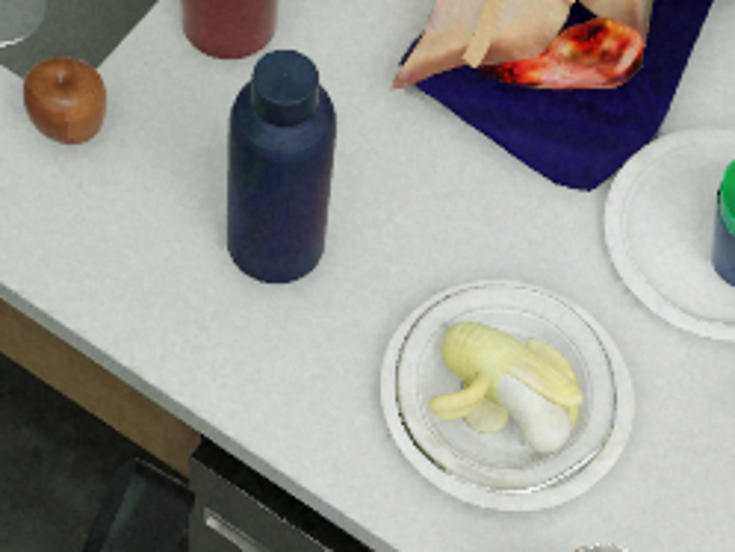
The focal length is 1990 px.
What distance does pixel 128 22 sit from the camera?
1.744 metres

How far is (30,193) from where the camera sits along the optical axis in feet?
4.863

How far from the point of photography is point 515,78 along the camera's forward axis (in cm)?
151.5

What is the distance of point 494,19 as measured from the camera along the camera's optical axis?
152.7 centimetres

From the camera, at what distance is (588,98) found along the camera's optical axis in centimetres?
153.0

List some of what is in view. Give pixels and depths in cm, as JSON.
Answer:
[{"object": "brown apple", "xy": [57, 107], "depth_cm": 146.0}]

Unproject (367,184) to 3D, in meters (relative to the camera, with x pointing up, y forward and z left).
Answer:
(0.069, 1.507, 0.000)

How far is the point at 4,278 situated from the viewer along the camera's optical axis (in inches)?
56.95

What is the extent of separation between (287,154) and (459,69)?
26.4 cm

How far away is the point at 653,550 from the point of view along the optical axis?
1.384m

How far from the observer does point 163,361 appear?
1.424 meters

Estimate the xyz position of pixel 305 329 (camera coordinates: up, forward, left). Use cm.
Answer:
(-3.8, 144.5, 4.5)
